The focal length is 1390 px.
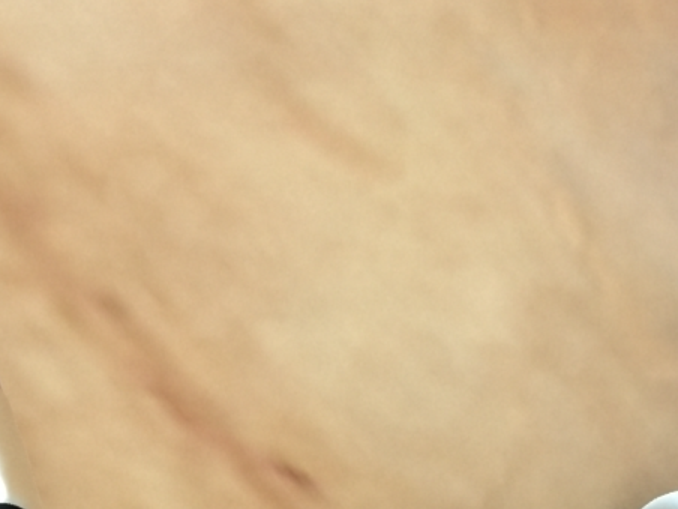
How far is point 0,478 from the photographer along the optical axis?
0.108m

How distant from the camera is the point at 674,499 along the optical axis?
7.87 inches

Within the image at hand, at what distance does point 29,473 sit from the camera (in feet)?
0.370

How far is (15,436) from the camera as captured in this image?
0.383 ft
